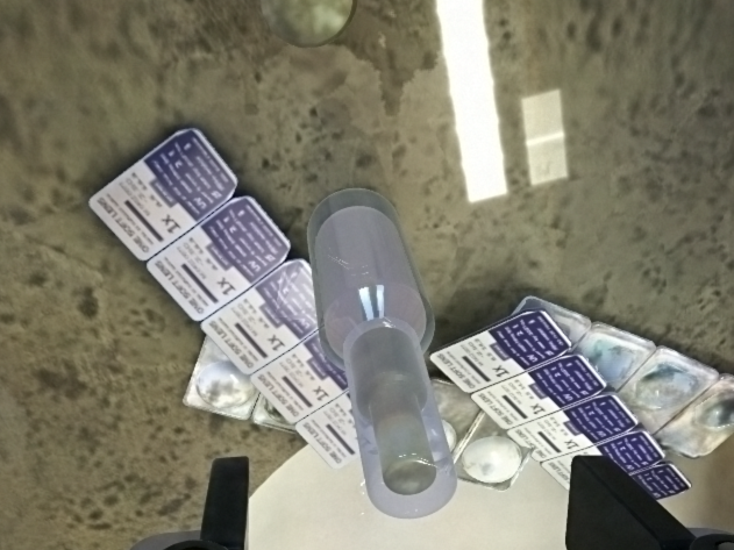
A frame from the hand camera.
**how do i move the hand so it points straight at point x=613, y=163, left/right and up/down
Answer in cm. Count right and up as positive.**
+9.2, +6.3

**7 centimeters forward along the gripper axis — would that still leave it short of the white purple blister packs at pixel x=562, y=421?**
Yes

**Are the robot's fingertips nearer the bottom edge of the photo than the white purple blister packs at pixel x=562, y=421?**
Yes

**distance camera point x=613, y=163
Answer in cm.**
27.3

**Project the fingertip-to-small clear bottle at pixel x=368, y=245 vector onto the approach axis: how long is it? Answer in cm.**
7.8

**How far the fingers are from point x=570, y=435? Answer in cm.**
18.2

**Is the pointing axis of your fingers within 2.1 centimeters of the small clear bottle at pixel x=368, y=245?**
No

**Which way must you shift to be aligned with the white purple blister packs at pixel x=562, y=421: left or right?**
right

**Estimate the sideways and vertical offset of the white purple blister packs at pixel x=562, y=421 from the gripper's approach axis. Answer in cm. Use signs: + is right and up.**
+9.1, -4.0

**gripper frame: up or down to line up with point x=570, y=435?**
down

